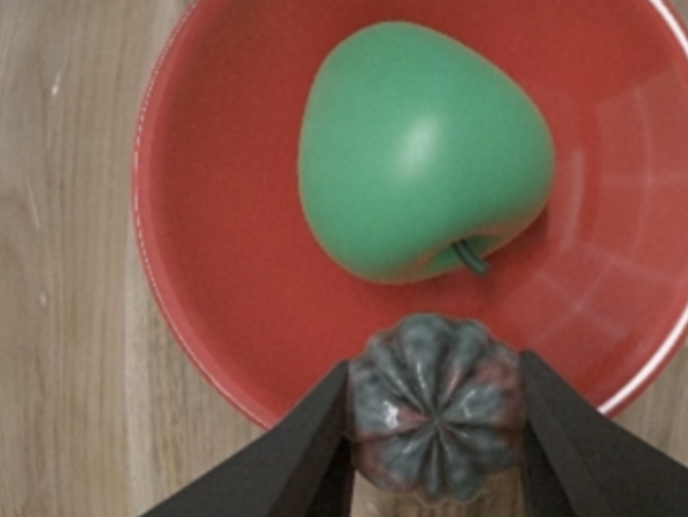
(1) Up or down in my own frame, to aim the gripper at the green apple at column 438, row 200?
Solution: up
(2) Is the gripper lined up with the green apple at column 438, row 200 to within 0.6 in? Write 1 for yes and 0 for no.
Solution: 0
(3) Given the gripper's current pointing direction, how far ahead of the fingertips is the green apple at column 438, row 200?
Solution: roughly 0.7 in
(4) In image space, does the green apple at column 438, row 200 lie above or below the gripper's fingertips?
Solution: above
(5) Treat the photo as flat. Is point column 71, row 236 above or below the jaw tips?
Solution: above
